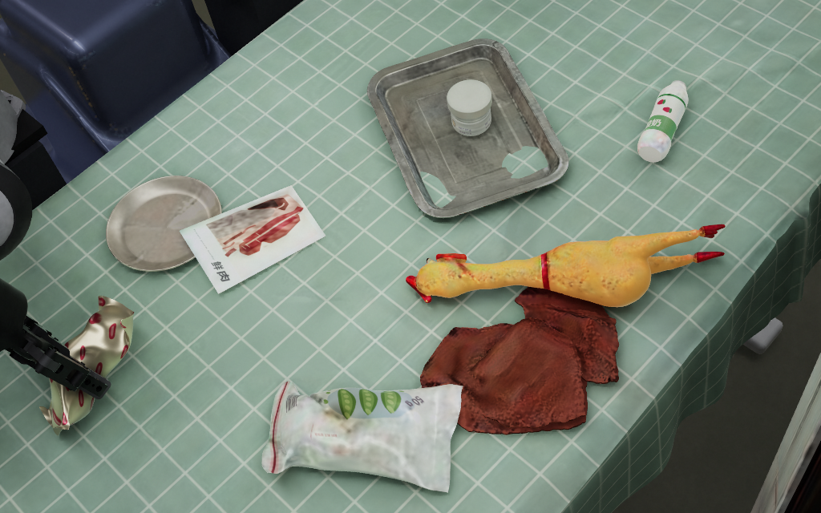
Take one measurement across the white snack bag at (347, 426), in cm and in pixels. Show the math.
True span ≈ 18.5 cm
Edges: (271, 418), (451, 438)
Apparent span = √((451 − 271)² + (438 − 418)²) = 181 px
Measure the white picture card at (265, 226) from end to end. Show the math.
True span ≈ 14.1 cm
Edges: (198, 262), (305, 205)
Apparent span = √((305 − 198)² + (262 − 205)²) = 121 px
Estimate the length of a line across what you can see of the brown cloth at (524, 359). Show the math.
True span ≈ 19.8 cm
Edges: (423, 368), (615, 352)
Apparent span = √((615 − 423)² + (368 − 352)²) = 193 px
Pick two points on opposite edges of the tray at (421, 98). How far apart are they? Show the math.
True span ≈ 18.7 cm
Edges: (394, 157), (534, 97)
Apparent span = √((534 − 394)² + (157 − 97)²) = 152 px
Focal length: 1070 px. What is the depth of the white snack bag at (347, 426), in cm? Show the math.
Distance = focal length × true span ÷ apparent span = 1070 × 18.5 ÷ 181 = 109.4 cm
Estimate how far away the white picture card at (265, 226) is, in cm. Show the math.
Distance = focal length × true span ÷ apparent span = 1070 × 14.1 ÷ 121 = 124.7 cm
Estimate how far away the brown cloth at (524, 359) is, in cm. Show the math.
Distance = focal length × true span ÷ apparent span = 1070 × 19.8 ÷ 193 = 109.8 cm
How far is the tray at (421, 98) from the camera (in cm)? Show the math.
Distance = focal length × true span ÷ apparent span = 1070 × 18.7 ÷ 152 = 131.6 cm
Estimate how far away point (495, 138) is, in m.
1.290
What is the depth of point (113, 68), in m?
1.485
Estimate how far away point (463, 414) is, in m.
1.080
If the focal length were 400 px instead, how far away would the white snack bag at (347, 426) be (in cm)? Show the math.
Distance = focal length × true span ÷ apparent span = 400 × 18.5 ÷ 181 = 40.9 cm
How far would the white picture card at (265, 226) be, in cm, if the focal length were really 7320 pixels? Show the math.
Distance = focal length × true span ÷ apparent span = 7320 × 14.1 ÷ 121 = 853.0 cm
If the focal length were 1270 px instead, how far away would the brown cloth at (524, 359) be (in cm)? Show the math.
Distance = focal length × true span ÷ apparent span = 1270 × 19.8 ÷ 193 = 130.3 cm
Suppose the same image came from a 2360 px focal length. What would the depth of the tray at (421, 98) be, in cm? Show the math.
Distance = focal length × true span ÷ apparent span = 2360 × 18.7 ÷ 152 = 290.3 cm
